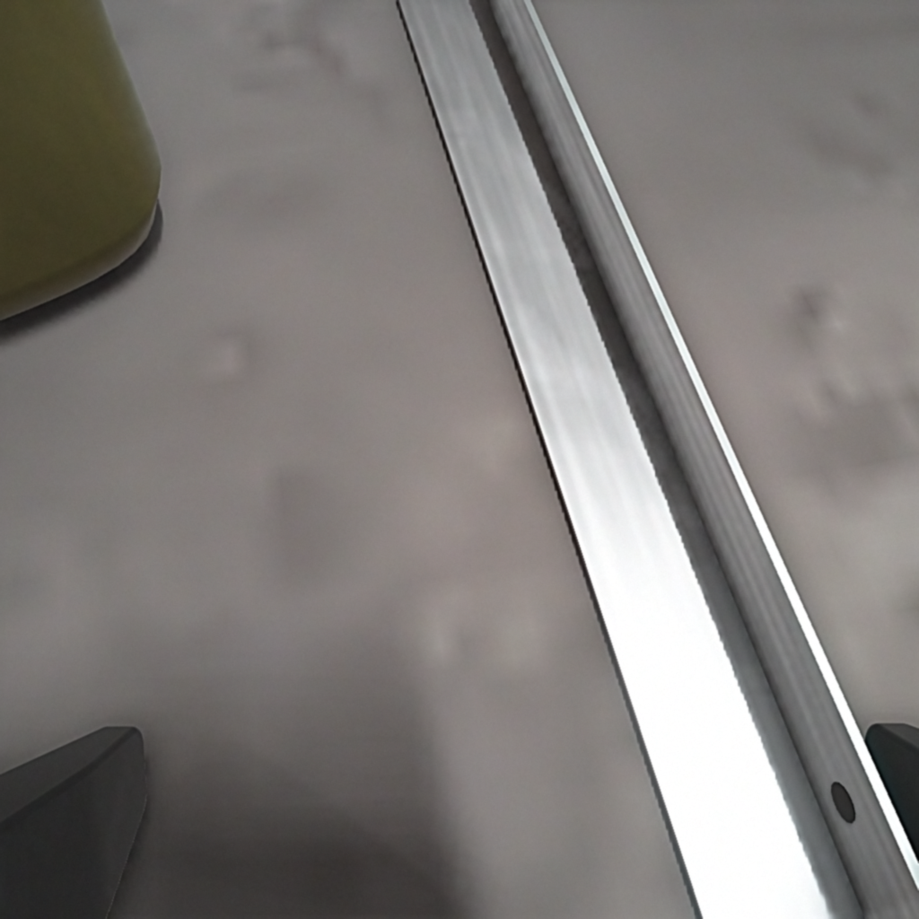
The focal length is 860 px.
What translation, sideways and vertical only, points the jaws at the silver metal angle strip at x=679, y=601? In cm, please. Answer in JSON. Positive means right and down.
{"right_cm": 2.5, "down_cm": -1.5}

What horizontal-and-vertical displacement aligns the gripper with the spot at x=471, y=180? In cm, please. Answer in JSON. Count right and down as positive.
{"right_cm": -0.2, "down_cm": -7.7}

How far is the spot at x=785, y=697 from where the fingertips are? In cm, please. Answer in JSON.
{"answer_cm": 3.7}

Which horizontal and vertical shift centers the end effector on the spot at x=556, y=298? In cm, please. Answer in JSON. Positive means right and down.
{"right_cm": 1.2, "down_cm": -5.6}

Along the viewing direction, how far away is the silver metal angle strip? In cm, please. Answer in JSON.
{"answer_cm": 11.9}

